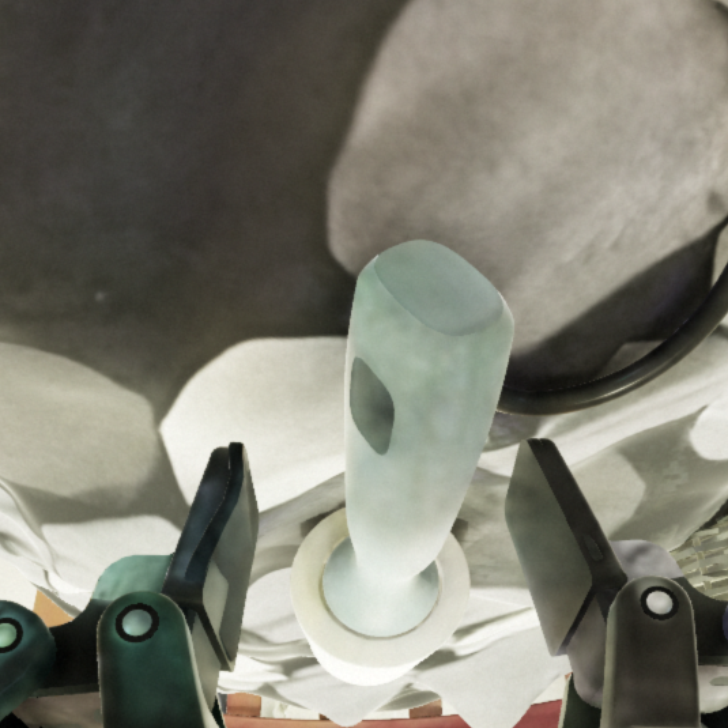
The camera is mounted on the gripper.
In camera coordinates, pixel x=34, y=578 has a depth of 236 mm.
The 3D distance between pixel x=217, y=542 and the lint roller at pixel x=421, y=432 comes to 34 mm.
In camera coordinates, the lint roller at pixel x=421, y=432 has a depth of 67 mm.
Of pixel x=127, y=324 and pixel x=251, y=52, the camera is closer to pixel x=251, y=52.
Pixel x=217, y=542 lies at roughly 70 mm from the camera.
The depth of pixel x=225, y=294 is 102 mm.
Pixel x=434, y=123 has a depth from the camera of 61 mm.
